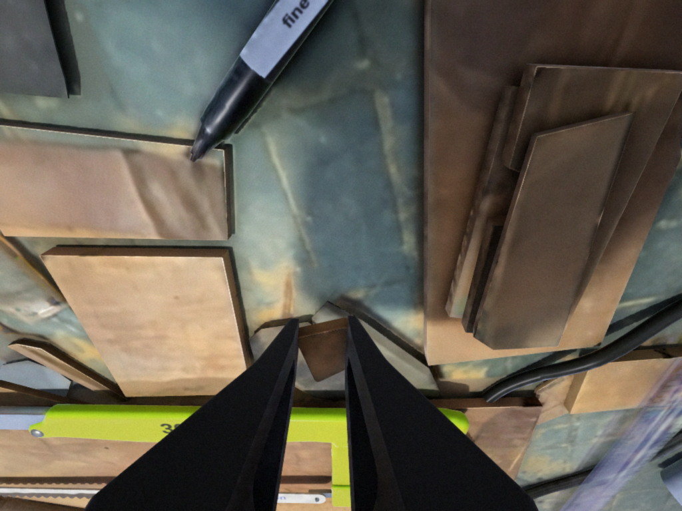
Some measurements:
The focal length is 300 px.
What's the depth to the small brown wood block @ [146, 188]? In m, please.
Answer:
0.120 meters
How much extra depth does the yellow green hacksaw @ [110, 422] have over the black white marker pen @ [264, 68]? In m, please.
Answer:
0.079 meters
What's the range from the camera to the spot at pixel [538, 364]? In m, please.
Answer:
0.181 meters
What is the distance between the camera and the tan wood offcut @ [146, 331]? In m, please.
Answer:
0.155 meters
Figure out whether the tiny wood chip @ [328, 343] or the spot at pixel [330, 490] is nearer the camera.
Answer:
The tiny wood chip @ [328, 343]
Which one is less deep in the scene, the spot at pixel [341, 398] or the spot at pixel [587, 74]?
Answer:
The spot at pixel [587, 74]
